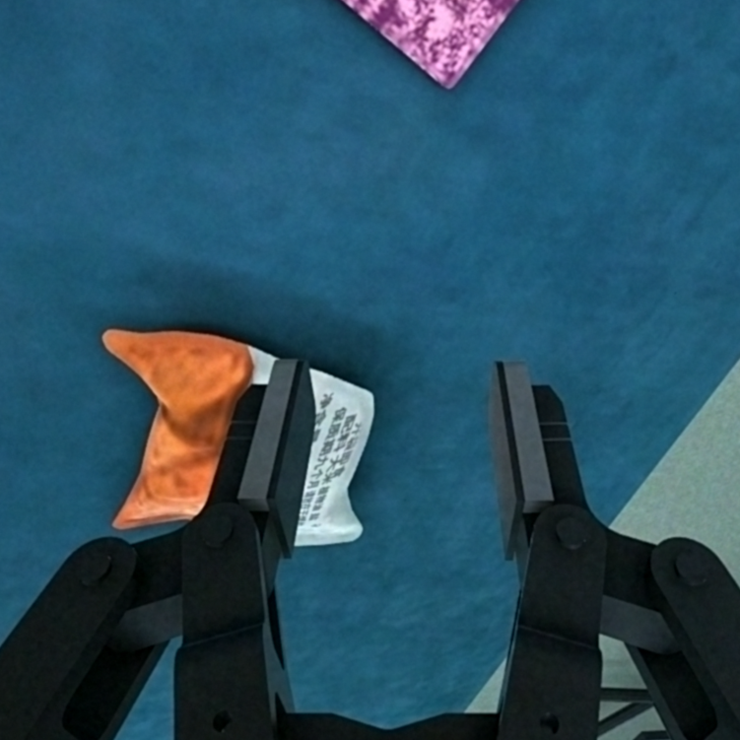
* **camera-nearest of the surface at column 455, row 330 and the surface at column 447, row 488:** The surface at column 455, row 330.
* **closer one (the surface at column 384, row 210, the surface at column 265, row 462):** The surface at column 265, row 462.
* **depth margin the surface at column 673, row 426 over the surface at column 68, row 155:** 11.8 centimetres.
